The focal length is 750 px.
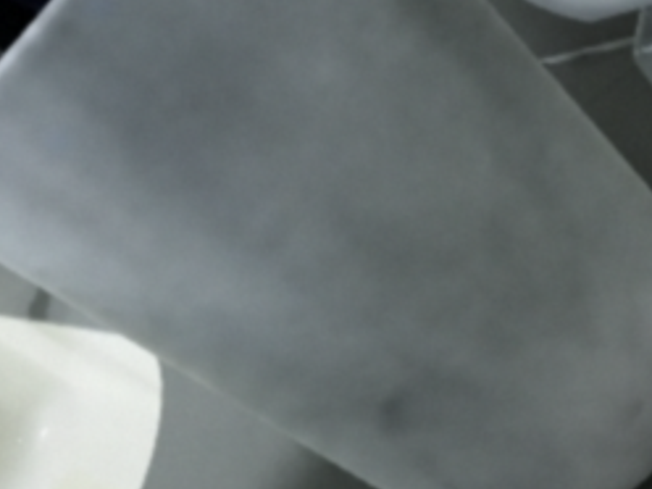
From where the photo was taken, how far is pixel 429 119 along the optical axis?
13.7 centimetres

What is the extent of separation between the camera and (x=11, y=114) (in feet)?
0.35

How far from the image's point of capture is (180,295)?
0.454ft

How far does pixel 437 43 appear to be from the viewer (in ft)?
0.45

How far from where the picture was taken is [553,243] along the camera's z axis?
162mm

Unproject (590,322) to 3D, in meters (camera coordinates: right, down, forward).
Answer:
(0.056, 0.015, 0.173)

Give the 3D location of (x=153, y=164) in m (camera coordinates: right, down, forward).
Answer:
(-0.028, -0.013, 0.117)

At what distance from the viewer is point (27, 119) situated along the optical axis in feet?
0.35

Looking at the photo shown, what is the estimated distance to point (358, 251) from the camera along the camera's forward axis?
0.455 ft

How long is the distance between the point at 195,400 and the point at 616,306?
22.6cm

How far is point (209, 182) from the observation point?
0.12m

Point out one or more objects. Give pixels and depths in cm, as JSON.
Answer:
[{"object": "white utensil holder", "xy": [251, 138], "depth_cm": 12.0}]

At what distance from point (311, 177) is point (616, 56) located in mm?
203

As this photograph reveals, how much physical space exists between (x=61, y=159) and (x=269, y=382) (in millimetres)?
70
